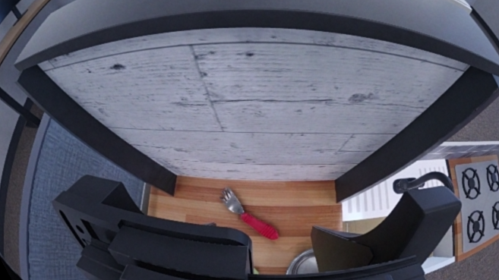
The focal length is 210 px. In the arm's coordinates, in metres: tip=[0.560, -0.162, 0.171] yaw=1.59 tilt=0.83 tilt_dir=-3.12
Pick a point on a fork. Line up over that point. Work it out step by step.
Fork: pixel (271, 231)
Spot straight below the gripper: (265, 224)
Offset right in the picture ≈ 0.011 m
Offset up in the picture ≈ -0.012 m
Picture right, in the arm's axes = (cos(yaw), sin(yaw)) = (cos(1.59), sin(1.59)) = (-0.019, 1.000)
Picture up, in the arm's axes = (-sin(yaw), cos(yaw)) = (-1.000, -0.019)
Move = offset right × picture right + offset up × picture up = 0.011 × (-0.019, 1.000) + (-0.012) × (-1.000, -0.019) = (0.012, 0.011) m
New position = tip + move = (0.560, -0.162) + (0.012, 0.011) = (0.572, -0.151) m
Length of the move = √(0.012² + 0.011²) = 0.016 m
Already lined up (within 0.02 m)? 0.016 < 0.02, so yes
